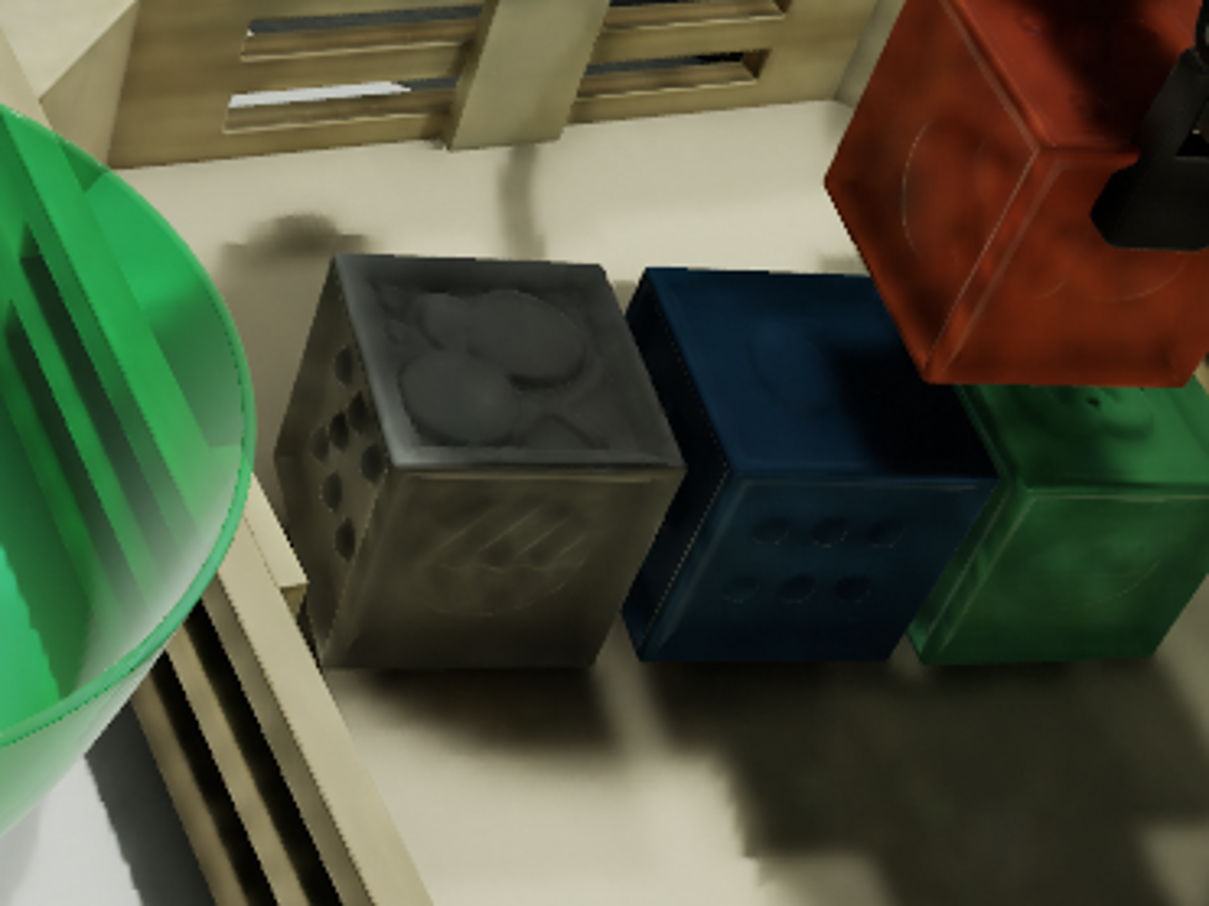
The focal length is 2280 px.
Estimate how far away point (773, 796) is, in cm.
41.5
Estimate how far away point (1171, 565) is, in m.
0.45
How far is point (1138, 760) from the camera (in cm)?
44.3
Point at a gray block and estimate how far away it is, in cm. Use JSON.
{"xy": [542, 451], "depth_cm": 39.1}
